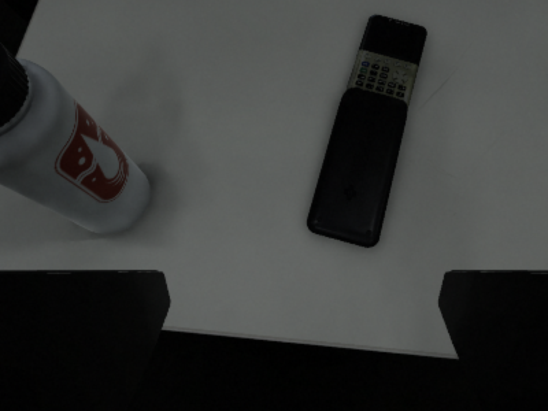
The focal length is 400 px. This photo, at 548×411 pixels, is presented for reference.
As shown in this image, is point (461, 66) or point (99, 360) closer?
point (99, 360)

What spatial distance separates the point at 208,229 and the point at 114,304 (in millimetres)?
399

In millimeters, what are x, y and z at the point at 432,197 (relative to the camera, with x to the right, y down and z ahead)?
(192, -9, 476)

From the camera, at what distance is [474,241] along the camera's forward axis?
457mm

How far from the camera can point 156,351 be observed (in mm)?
1129

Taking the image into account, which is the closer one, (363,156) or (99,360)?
(99,360)

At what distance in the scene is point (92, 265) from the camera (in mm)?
472

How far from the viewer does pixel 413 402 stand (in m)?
1.06

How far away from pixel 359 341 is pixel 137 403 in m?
0.88

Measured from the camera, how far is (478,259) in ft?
1.48

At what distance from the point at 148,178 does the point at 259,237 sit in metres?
0.15

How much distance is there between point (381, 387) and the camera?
1074mm

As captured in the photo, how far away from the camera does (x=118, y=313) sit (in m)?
0.08

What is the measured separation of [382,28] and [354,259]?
1.050ft

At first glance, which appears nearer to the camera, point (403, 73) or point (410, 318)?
point (410, 318)

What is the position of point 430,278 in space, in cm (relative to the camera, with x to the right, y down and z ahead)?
(17.8, 8.3, 44.7)

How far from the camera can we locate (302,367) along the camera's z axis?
1.10 meters
